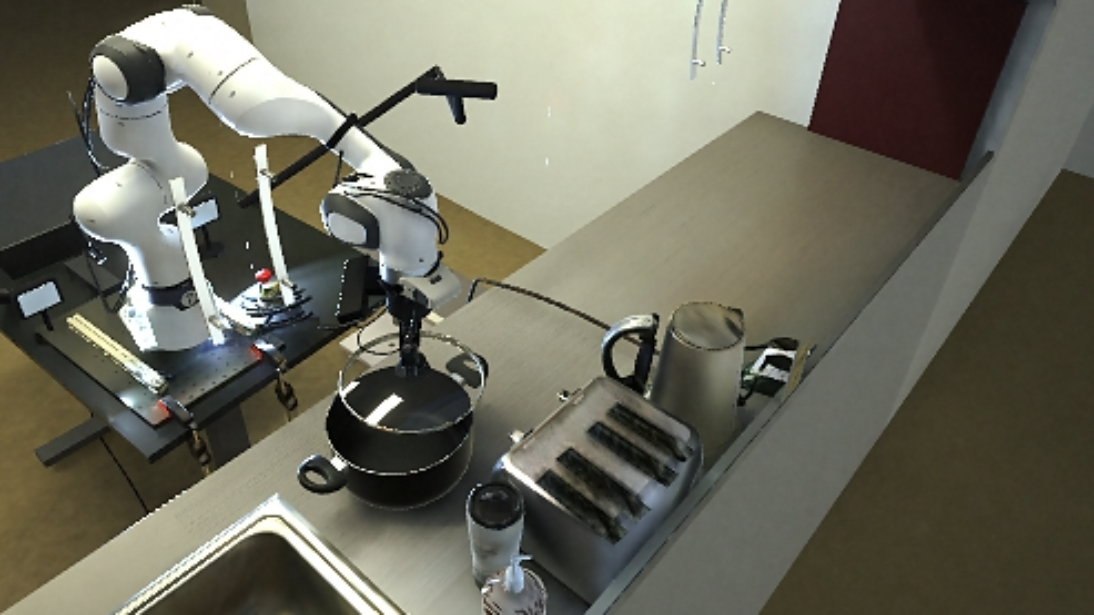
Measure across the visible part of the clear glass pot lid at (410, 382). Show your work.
Physical size: about 24.7 cm
Endpoints: (339, 382), (485, 382)
Size in pixels = 485 - 339 = 146 px
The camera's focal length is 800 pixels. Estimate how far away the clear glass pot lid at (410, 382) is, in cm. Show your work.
Depth = focal length * physical size / size in pixels = 800 * 24.7 / 146 = 135.3 cm
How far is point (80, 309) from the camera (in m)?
1.793
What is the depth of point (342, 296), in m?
1.219
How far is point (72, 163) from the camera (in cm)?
217.4
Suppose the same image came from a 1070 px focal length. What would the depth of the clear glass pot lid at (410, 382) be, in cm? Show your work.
Depth = focal length * physical size / size in pixels = 1070 * 24.7 / 146 = 181.0 cm
